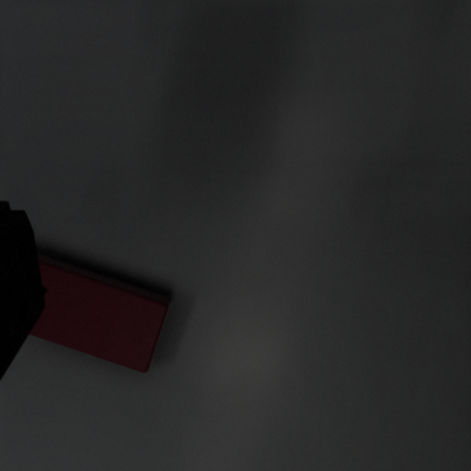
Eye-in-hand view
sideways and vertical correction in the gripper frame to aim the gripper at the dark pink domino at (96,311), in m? 0.04m to the left, then 0.04m down
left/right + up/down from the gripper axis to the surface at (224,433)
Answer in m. 0.01m to the left, then 0.08m down
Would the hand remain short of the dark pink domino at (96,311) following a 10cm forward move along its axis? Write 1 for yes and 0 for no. 0
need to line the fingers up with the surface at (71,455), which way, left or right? left
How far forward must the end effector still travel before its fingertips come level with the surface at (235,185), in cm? about 7cm
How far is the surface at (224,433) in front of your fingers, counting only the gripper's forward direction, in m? about 0.05m
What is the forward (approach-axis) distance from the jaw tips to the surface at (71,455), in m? about 0.05m
